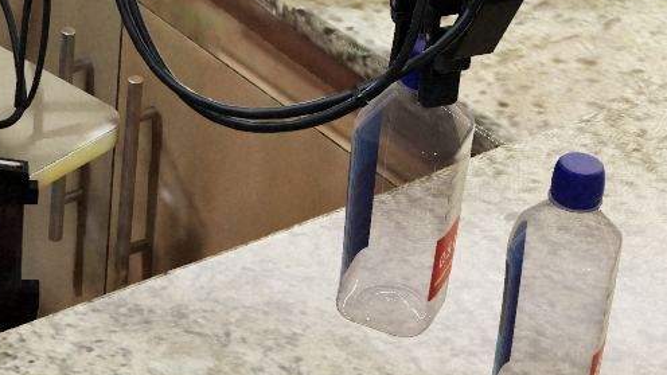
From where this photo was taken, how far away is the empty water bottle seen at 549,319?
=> 1.71 m
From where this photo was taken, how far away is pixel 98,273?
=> 2.55 m
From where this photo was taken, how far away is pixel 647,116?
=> 2.10 m
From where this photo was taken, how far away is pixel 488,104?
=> 2.10 m
